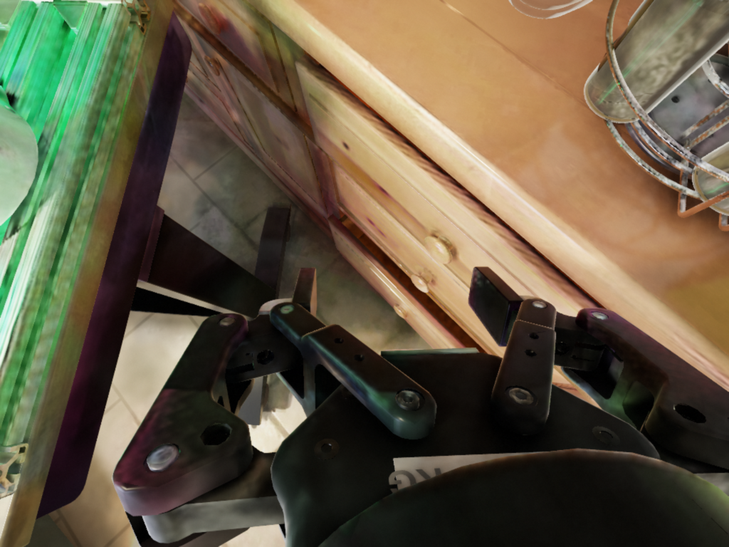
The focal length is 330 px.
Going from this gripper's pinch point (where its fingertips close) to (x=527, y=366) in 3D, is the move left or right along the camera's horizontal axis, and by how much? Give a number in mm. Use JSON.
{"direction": "right", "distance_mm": 27}

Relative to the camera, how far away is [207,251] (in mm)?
576

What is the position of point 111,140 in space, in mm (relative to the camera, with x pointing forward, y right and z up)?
(349, -266, 140)

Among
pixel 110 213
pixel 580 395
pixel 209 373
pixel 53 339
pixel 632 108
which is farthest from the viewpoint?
pixel 580 395

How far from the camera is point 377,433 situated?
0.239 feet

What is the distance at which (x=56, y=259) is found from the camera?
30.8 cm

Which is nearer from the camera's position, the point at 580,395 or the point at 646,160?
the point at 646,160

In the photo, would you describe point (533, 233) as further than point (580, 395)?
No

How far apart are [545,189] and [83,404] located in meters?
0.466

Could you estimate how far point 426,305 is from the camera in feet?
3.090

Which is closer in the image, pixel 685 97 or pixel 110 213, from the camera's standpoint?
pixel 685 97

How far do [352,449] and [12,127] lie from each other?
1.301 ft

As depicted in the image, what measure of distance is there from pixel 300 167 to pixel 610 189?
710 millimetres

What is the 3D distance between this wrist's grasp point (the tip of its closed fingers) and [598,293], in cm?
15.1

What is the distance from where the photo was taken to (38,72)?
1.123 ft

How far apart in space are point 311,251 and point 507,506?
1.132 meters

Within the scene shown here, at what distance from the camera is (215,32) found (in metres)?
0.512

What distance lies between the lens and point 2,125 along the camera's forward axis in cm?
27.3

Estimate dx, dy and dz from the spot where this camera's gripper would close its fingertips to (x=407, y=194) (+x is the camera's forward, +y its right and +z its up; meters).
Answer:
(0.221, 0.037, 0.097)

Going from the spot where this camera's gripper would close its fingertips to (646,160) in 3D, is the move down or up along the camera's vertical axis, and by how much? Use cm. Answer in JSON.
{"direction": "up", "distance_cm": 7.8}

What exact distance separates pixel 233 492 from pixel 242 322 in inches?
2.03

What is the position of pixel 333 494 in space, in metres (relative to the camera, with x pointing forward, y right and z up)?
(0.060, -0.006, -0.040)

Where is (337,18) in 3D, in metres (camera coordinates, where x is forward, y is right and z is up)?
(0.256, -0.021, 0.197)

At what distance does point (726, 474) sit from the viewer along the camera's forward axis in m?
0.074

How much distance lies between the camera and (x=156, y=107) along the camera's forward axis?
42.2 centimetres

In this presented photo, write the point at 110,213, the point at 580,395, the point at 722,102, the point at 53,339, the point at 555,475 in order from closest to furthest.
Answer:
the point at 555,475
the point at 722,102
the point at 53,339
the point at 110,213
the point at 580,395

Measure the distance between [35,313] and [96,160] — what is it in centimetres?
15.6
